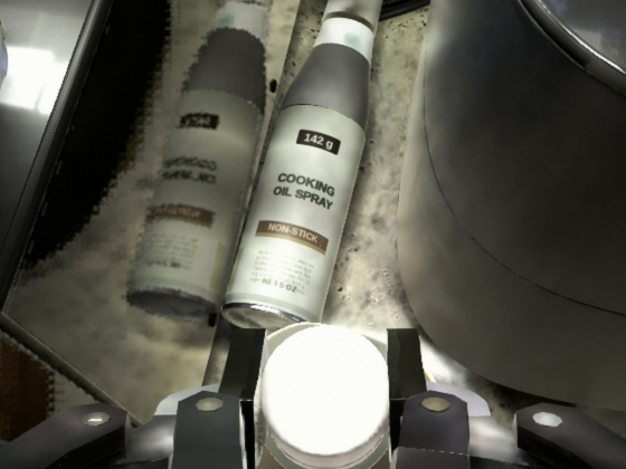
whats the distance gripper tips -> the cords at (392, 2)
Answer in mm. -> 407
